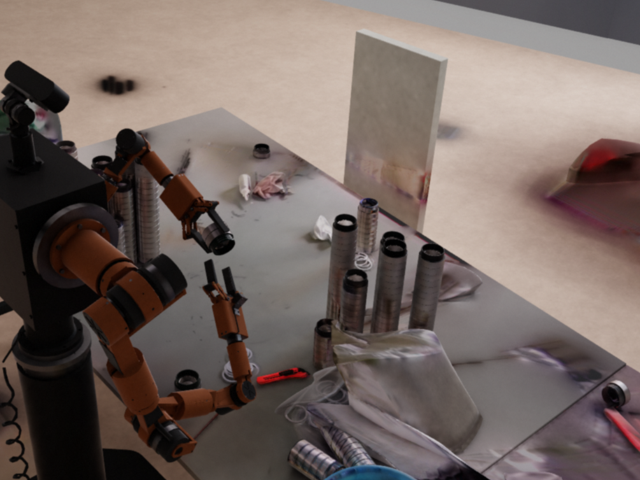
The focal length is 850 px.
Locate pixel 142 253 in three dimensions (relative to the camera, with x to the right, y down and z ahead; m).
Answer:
(-0.558, 0.041, 2.658)

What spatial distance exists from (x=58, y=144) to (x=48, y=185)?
1.158 metres

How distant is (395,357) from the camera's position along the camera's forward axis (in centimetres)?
202.3

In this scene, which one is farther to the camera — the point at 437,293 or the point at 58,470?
the point at 437,293

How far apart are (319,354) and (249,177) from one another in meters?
1.032

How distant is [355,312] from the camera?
228.3cm

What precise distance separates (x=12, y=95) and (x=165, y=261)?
1.436ft

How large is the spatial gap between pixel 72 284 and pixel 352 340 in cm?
78.9

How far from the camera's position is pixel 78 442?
1.915 m

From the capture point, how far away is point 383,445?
6.600 feet

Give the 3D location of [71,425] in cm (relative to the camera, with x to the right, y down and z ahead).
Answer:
(-55.1, 41.2, 187.9)

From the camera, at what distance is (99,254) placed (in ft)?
4.800

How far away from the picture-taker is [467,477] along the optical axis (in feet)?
6.440

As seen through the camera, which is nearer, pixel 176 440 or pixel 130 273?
pixel 130 273

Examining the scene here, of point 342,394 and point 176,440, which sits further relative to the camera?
point 342,394

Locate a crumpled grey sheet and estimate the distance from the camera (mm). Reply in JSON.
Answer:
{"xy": [412, 377], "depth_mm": 2040}

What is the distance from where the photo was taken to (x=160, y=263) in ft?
4.691

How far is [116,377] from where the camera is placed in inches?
58.33
